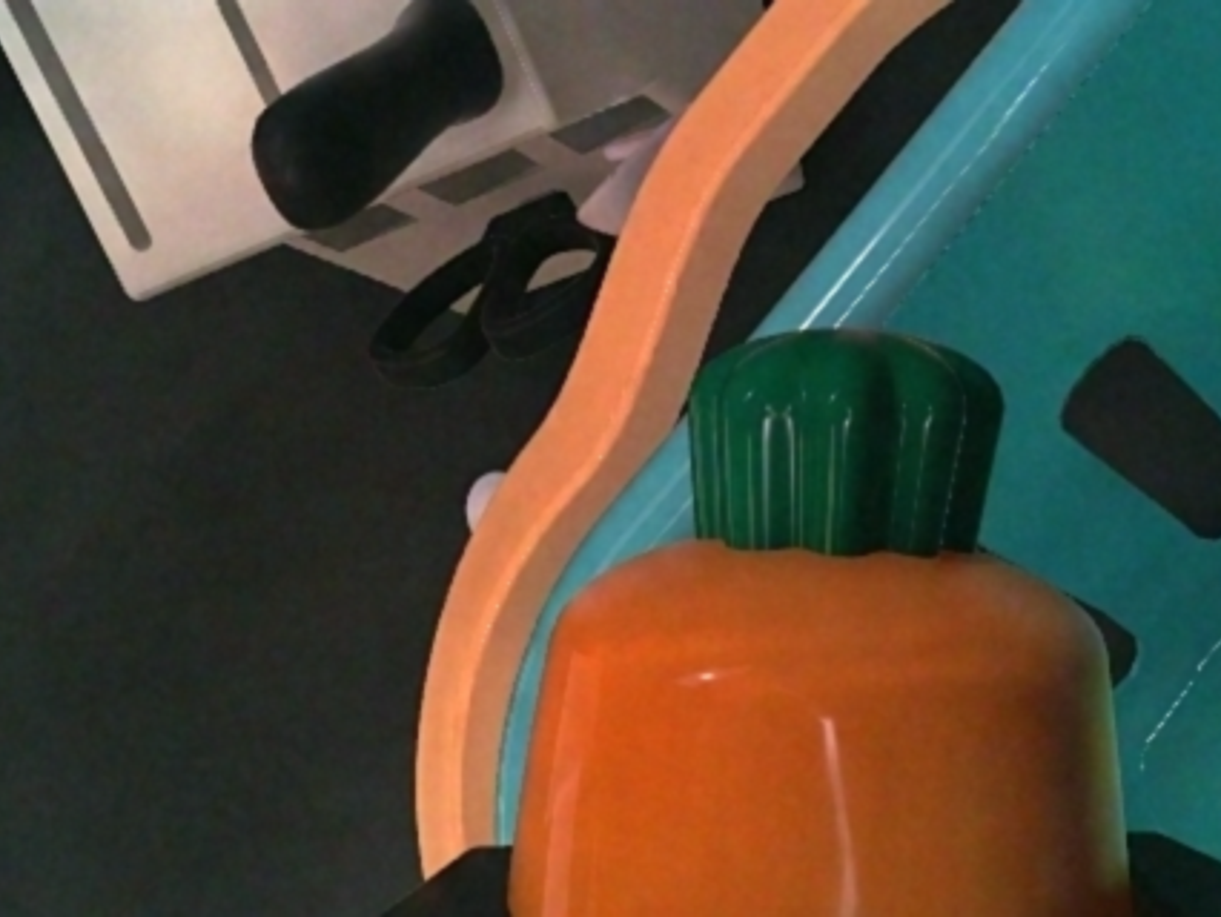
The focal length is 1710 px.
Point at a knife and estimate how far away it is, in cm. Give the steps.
Position in the image: (345, 118)
Edges: (341, 60), (413, 160)
Span in the image = √((413 − 341)² + (160 − 60)²) = 123 px
Physical span ≈ 1.3 cm
Depth = focal length × physical span / span in the image = 1710 × 1.3 / 123 = 18.1 cm
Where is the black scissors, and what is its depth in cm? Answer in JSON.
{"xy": [534, 219], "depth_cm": 26.9}
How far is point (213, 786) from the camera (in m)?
0.347
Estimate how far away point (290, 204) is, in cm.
16.6
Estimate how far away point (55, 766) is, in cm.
36.5
